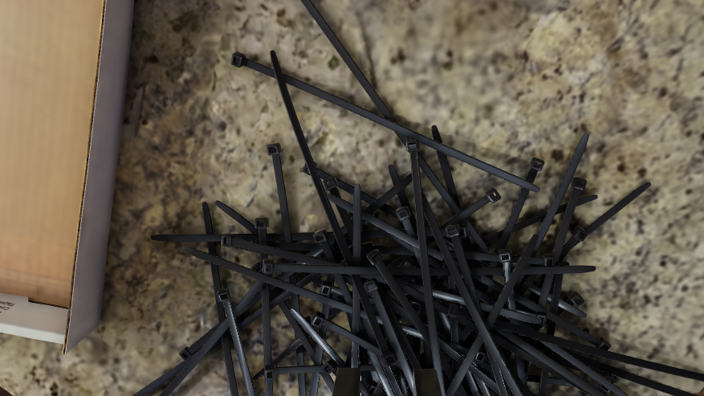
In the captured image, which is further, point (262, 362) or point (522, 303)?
point (262, 362)

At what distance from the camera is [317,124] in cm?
34.6

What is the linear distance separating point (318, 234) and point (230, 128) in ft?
0.271

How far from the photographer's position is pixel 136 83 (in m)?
0.354

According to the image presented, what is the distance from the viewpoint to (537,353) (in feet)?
1.114

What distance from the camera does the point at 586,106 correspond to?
0.327 meters

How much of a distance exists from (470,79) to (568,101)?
58 millimetres

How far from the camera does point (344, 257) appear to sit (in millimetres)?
333

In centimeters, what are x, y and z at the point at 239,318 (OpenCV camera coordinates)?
(-7.0, 7.5, 37.3)

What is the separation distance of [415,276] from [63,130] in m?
0.229

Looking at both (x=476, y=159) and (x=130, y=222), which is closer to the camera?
(x=476, y=159)

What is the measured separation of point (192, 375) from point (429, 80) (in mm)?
238

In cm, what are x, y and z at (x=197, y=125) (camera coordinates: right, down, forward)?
(-9.1, -4.3, 35.4)

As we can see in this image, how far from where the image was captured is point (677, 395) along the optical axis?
1.139 ft

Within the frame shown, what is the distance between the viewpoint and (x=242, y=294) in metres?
0.370

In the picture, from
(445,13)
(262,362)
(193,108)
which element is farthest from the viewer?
(262,362)

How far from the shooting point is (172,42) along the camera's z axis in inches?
13.67

